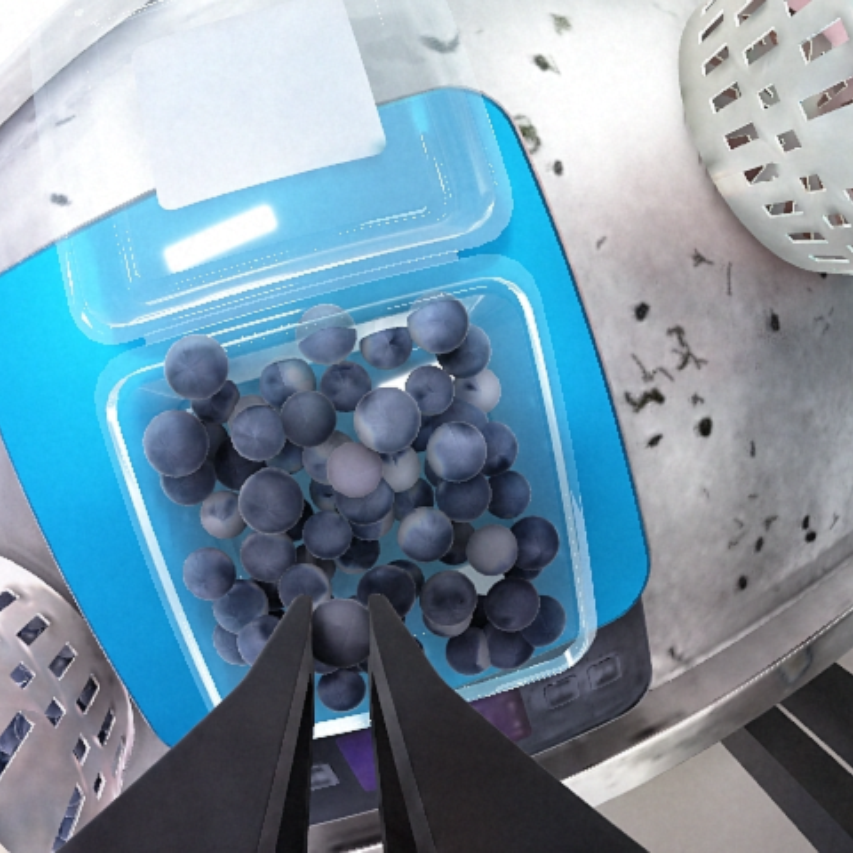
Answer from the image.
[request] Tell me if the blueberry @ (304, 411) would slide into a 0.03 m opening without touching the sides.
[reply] Yes
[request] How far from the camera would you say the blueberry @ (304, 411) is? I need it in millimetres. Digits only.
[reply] 130
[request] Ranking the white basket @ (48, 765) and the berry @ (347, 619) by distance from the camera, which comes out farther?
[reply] white basket
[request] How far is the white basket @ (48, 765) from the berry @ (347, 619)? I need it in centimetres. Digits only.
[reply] 11.8
